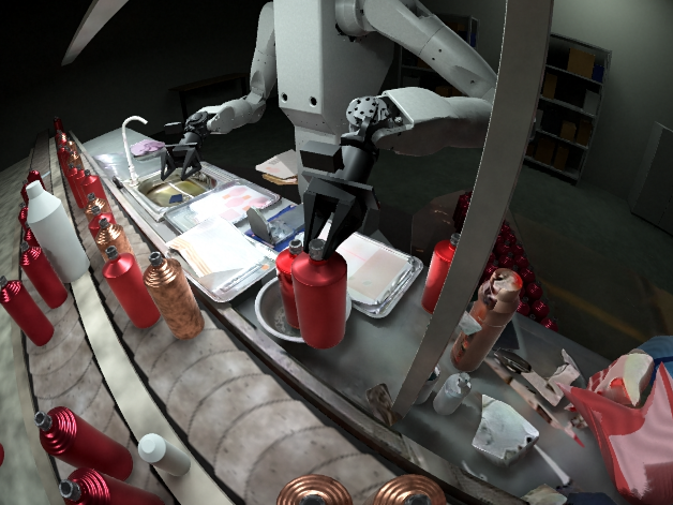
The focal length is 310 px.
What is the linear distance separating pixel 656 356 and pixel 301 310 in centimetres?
76.4

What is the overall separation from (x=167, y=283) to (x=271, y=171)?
1.397 metres

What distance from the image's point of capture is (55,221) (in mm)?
562

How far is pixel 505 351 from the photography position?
0.599 m

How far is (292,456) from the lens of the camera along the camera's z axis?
418mm

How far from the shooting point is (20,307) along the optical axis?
434 millimetres

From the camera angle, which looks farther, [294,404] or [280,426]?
[294,404]

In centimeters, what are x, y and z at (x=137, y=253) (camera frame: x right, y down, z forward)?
(-59.2, 0.9, 79.2)

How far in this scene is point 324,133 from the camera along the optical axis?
89.6cm

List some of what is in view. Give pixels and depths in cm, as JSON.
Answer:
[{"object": "copper-orange bottle", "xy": [463, 354], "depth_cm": 55.5}, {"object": "red bottle", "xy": [316, 295], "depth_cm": 41.3}]

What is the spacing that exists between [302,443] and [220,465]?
14.2 centimetres

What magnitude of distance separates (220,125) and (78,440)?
0.864 meters

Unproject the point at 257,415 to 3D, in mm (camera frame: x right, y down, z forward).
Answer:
(-133, 281, 470)

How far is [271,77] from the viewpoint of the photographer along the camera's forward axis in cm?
102.3

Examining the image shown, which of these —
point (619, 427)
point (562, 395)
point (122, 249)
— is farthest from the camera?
point (122, 249)

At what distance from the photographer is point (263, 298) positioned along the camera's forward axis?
0.671 meters

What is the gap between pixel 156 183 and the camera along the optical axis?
131.8 centimetres

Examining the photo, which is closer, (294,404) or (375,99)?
(375,99)
